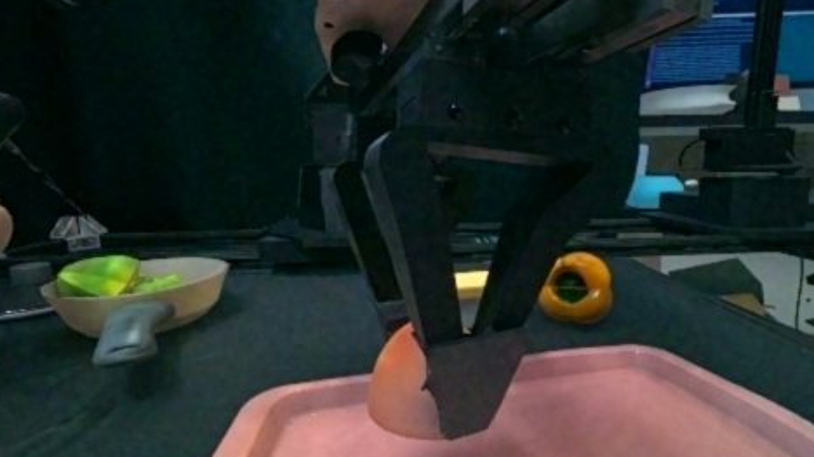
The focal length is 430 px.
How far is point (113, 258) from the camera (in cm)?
31.5
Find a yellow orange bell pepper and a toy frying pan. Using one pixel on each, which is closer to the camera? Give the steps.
Yellow orange bell pepper: at (571, 301), depth ~ 30.2 cm
Toy frying pan: at (159, 310), depth ~ 26.8 cm
Depths: 26.8 < 30.2
Closer to the camera: toy frying pan
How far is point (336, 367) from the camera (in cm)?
24.6
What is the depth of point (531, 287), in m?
0.103
